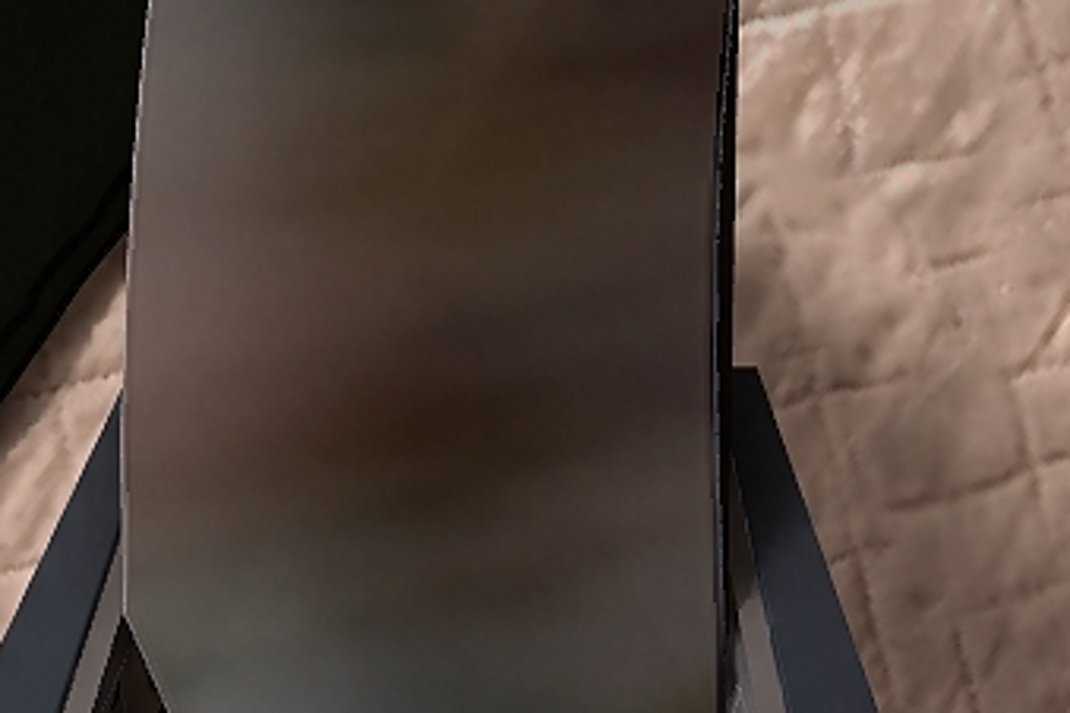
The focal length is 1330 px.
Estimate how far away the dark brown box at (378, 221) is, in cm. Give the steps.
Actual size ~ 4.6 cm
Edges: (130, 216), (735, 230)
Size in the image = sqrt((735 - 130)**2 + (230 - 216)**2) = 605 px
Distance from the camera = focal length * actual size / size in the image = 1330 * 4.6 / 605 = 10.1 cm
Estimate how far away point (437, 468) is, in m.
0.099
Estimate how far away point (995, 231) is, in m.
0.248
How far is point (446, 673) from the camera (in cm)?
9.8
